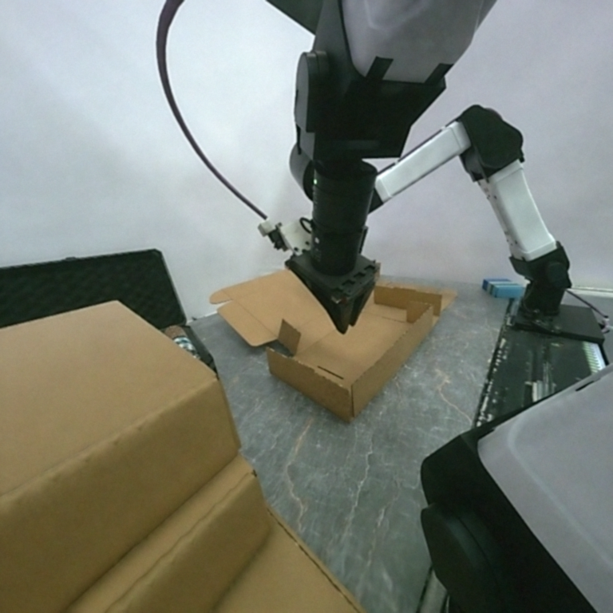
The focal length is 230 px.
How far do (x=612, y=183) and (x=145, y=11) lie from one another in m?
1.241

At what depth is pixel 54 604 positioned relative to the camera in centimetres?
8.7

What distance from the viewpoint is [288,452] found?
27.4 cm

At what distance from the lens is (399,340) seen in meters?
0.378

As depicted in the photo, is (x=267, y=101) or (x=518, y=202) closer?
(x=518, y=202)

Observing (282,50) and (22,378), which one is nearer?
(22,378)

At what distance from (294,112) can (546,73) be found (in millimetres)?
916

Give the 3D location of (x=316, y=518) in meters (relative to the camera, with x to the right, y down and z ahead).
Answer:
(0.009, 0.198, 0.211)

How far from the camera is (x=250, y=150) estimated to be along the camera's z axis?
2.551 ft

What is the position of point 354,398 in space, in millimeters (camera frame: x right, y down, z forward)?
(64, 123, 301)

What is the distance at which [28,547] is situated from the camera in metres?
0.079

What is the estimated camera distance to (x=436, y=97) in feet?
0.472

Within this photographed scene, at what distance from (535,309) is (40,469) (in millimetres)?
738

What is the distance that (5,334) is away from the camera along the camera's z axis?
20.8 cm

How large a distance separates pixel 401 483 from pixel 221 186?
0.846m

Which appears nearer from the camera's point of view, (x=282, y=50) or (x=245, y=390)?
(x=245, y=390)

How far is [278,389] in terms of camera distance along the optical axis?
38.0 centimetres
